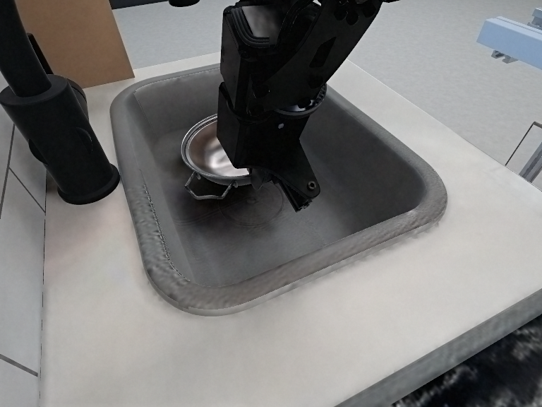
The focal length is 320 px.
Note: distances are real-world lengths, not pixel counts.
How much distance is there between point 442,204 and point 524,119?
164.6 centimetres

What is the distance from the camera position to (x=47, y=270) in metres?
0.166

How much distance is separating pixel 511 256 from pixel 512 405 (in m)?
0.074

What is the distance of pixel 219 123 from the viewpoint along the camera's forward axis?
0.184 m

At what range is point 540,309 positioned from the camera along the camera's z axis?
0.462 ft

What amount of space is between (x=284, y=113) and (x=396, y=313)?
108 millimetres

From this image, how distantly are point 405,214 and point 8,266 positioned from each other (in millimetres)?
192

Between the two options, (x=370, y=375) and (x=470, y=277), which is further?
(x=470, y=277)

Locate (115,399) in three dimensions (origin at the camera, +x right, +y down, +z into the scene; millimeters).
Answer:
(-60, 76, 126)

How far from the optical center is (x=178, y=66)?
0.324 meters

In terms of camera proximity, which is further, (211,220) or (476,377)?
(211,220)

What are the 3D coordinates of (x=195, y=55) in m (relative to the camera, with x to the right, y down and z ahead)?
(-0.462, -0.901, 1.968)

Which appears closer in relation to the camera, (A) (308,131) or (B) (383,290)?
(B) (383,290)

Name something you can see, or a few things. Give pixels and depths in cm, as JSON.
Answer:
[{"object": "pot", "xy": [204, 156], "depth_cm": 30.5}]

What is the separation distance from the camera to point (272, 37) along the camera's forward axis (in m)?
0.127

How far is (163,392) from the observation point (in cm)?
12.7

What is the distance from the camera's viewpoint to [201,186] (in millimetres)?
302

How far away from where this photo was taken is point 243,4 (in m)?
0.132
